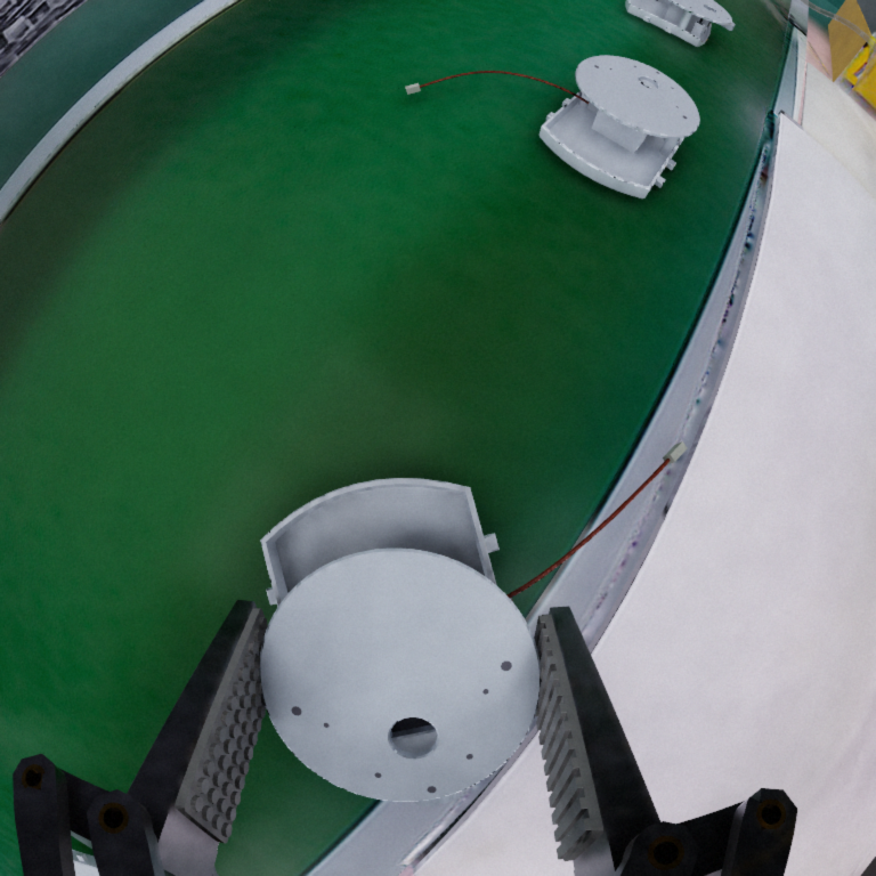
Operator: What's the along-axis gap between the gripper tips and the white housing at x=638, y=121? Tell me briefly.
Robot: Roughly 11.8 centimeters ahead of the tips.
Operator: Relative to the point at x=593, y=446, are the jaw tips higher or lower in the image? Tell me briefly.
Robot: The jaw tips are lower in the image.
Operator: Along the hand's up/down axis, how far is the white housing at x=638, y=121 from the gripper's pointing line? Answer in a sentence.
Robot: Shift 15.6 centimeters up to line up.
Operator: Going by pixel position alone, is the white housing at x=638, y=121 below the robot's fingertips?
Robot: No.
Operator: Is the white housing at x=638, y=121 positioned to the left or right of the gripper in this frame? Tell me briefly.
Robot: right
